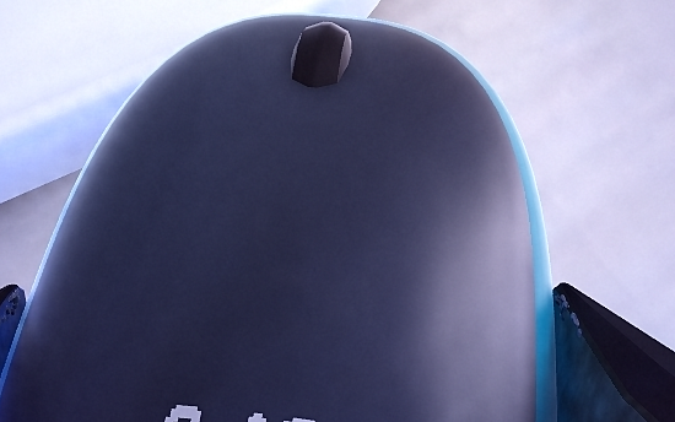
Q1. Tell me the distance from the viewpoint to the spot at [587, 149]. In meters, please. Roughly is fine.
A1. 0.22 meters

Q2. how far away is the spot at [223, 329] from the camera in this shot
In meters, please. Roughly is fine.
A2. 0.09 meters

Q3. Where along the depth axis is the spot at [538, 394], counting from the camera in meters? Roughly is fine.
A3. 0.10 meters

